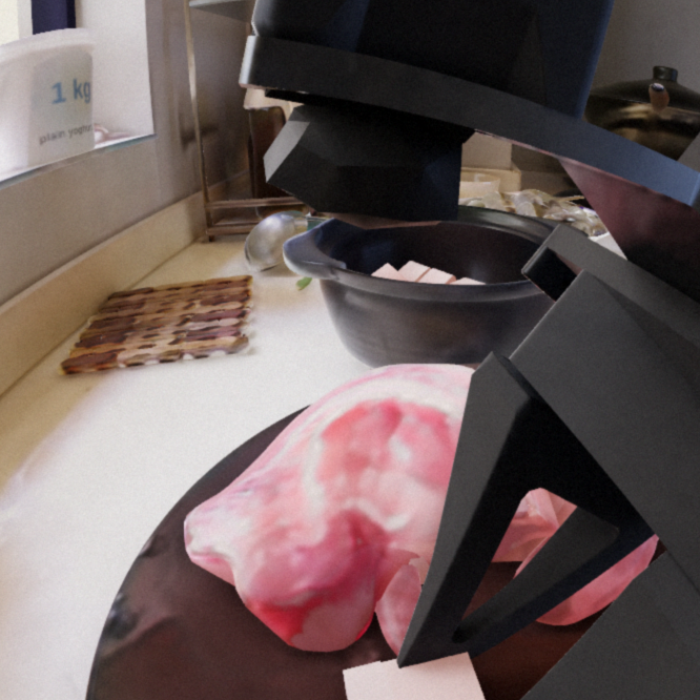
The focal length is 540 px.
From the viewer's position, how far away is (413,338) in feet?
0.988

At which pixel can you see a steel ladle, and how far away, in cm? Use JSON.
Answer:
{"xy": [266, 246], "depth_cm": 53.0}

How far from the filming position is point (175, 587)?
0.528 ft

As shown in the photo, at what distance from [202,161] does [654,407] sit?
638 mm

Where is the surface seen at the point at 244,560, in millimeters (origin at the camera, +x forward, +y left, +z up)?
(139, 30, -57)

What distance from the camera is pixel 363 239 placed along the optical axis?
409mm

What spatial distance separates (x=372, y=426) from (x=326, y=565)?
0.051 meters

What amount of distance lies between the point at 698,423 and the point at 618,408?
0.013 meters

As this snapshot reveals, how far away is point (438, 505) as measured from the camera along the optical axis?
0.501ft

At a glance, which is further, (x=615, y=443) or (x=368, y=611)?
(x=368, y=611)

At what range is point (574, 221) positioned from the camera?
493 millimetres

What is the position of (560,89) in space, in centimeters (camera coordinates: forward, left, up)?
(3.4, -1.5, 1.9)

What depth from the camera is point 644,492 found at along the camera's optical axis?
0.200 feet

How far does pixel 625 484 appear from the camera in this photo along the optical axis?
0.209 feet

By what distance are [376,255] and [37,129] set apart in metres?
0.312

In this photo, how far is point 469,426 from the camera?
10.2 centimetres

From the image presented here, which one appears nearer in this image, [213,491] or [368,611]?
[368,611]

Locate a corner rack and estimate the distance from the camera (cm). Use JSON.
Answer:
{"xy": [222, 3], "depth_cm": 54.0}

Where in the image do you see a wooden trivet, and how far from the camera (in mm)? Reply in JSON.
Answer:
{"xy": [199, 318], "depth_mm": 429}

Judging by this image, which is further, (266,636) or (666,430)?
(266,636)

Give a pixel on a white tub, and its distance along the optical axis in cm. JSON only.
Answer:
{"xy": [27, 99], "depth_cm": 37.2}
